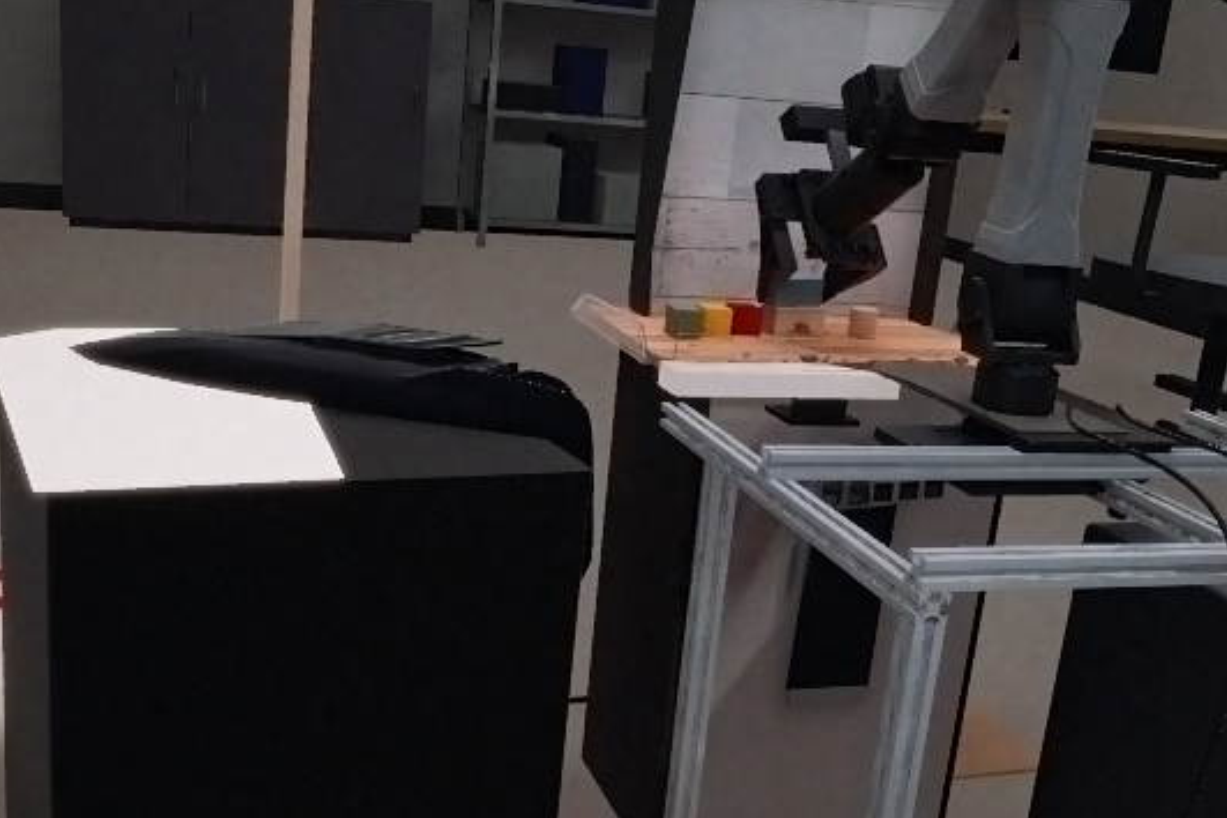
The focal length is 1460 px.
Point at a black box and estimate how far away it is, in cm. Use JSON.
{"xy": [257, 664], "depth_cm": 107.2}
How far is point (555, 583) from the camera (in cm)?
115.6
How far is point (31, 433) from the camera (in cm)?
108.8
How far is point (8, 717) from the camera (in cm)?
139.6
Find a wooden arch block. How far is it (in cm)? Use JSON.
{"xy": [816, 320], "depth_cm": 150.2}
